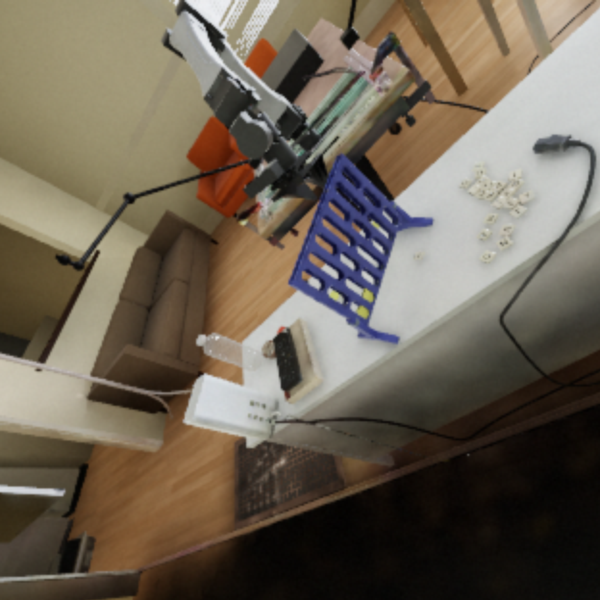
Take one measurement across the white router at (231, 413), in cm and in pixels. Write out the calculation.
Actual span ~ 10.4 cm
Opposite edges: (227, 432), (238, 384)
Span in pixels = sqrt((238 - 227)**2 + (432 - 384)**2) = 49 px
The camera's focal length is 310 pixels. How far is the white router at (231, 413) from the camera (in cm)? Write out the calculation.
Depth = focal length * actual span / span in pixels = 310 * 10.4 / 49 = 65.8 cm
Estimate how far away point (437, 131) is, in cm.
169.2
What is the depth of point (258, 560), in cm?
142.7
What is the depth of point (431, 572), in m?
0.932
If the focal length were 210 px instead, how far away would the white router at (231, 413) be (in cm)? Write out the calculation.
Depth = focal length * actual span / span in pixels = 210 * 10.4 / 49 = 44.6 cm
